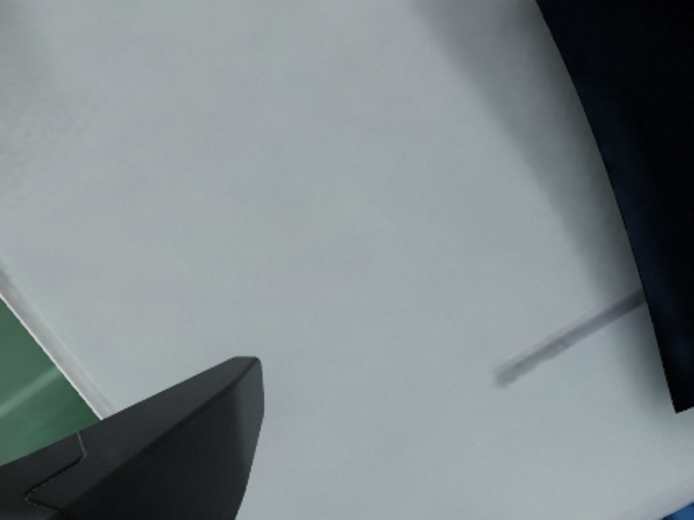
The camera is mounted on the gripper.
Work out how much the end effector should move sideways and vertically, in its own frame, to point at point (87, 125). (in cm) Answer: left: 9.0, up: 3.4
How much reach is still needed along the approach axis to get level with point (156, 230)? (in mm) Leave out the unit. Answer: 61
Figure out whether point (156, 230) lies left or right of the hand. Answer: left
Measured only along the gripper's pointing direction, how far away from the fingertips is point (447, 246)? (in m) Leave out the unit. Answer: 0.057
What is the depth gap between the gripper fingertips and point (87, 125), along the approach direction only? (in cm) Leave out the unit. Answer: 6.4
